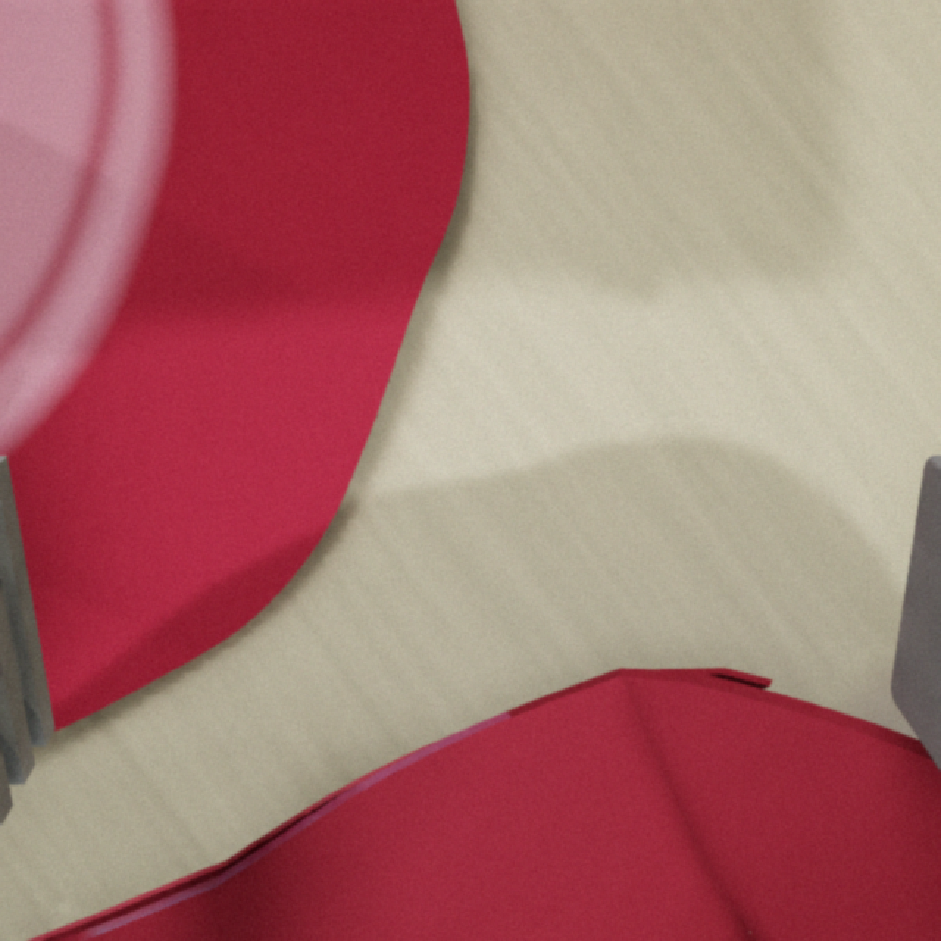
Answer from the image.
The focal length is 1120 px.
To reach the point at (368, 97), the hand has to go left.
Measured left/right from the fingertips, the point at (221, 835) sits 0.03 meters left.
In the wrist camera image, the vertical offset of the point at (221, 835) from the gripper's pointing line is 0.06 meters down.
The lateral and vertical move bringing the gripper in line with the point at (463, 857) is 0.00 meters left and 0.03 meters down.
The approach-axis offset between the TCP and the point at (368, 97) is 0.07 meters.
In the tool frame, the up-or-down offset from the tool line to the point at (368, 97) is 0.03 meters up.
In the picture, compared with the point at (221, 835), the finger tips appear higher.
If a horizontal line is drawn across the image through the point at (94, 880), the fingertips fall above it.
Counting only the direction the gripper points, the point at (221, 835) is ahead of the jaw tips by 0.05 meters.
